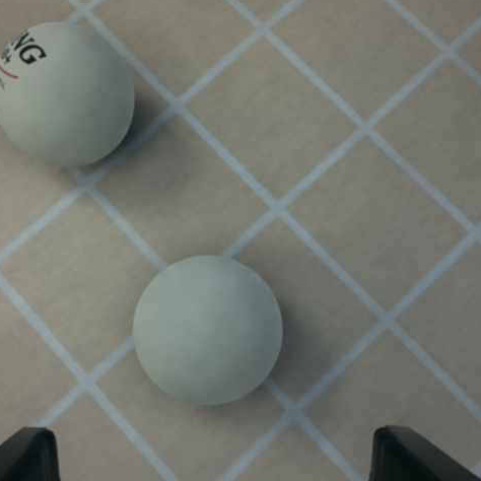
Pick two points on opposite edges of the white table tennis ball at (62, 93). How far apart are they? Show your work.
Actual size ≈ 3.8 cm
Edge pixels: (62, 22), (62, 166)
Apparent size = 166 - 22 = 144 px
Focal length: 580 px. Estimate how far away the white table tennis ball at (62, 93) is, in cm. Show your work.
Distance from the camera = focal length × actual size / apparent size = 580 × 3.8 / 144 = 15.3 cm
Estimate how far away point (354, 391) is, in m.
0.174
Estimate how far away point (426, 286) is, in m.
0.181
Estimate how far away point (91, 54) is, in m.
0.154
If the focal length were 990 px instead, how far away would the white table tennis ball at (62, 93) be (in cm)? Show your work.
Distance from the camera = focal length × actual size / apparent size = 990 × 3.8 / 144 = 26.1 cm
